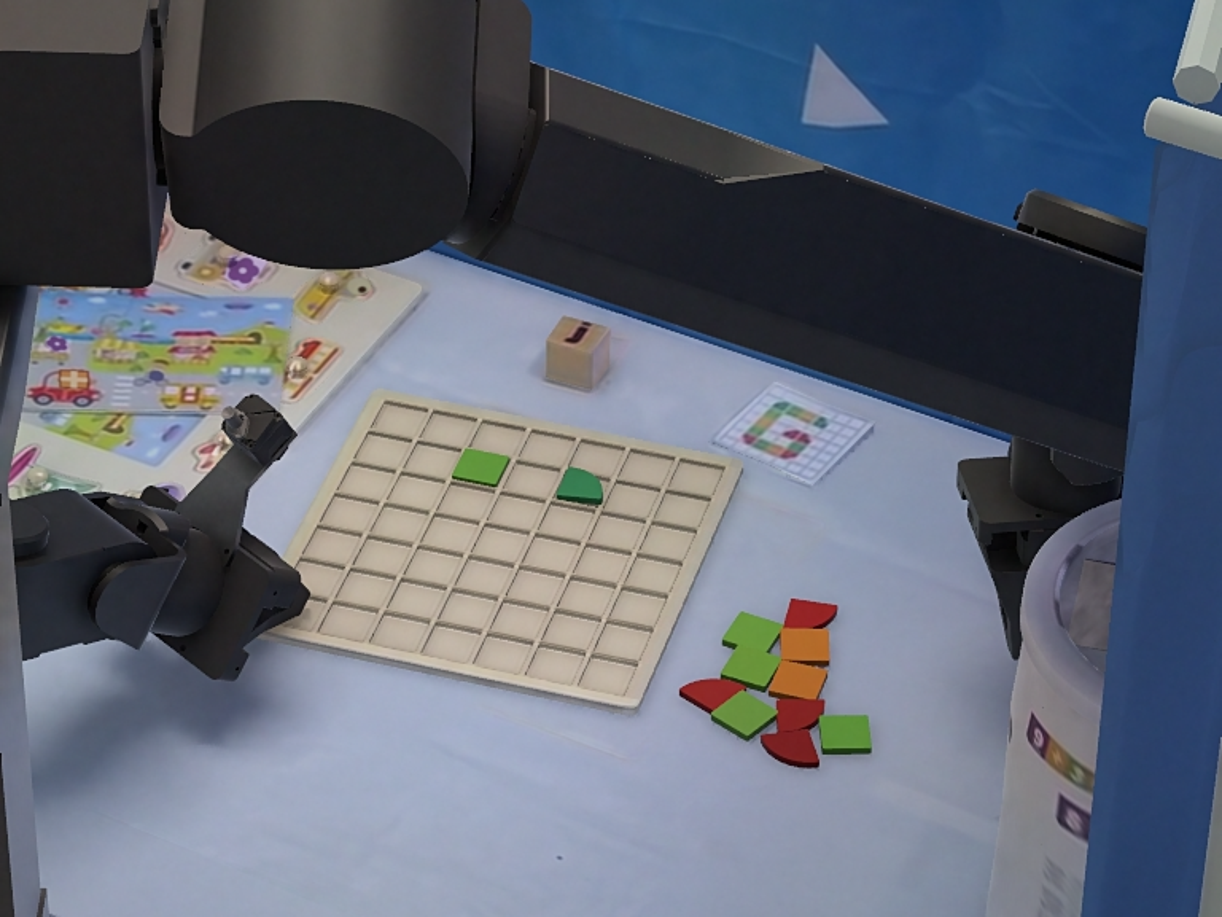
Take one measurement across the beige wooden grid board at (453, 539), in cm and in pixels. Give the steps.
True size ≈ 22.0 cm
Edges: (308, 509), (692, 589)
Apparent size = √((692 - 308)² + (589 - 509)²) = 392 px
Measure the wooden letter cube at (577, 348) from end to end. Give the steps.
True size ≈ 3.6 cm
Edges: (569, 383), (585, 321)
Apparent size = √((585 - 569)² + (383 - 321)²) = 64 px
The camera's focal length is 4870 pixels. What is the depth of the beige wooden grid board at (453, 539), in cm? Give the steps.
Depth = focal length · true size / apparent size = 4870 · 22.0 / 392 = 273.3 cm
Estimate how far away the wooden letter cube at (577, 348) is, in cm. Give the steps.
Depth = focal length · true size / apparent size = 4870 · 3.6 / 64 = 273.9 cm
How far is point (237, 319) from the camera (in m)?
2.821
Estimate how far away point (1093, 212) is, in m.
2.115
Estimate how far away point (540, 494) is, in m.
2.707
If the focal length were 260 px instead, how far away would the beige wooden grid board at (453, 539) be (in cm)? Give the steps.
Depth = focal length · true size / apparent size = 260 · 22.0 / 392 = 14.6 cm
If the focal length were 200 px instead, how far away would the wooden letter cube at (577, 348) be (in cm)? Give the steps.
Depth = focal length · true size / apparent size = 200 · 3.6 / 64 = 11.2 cm
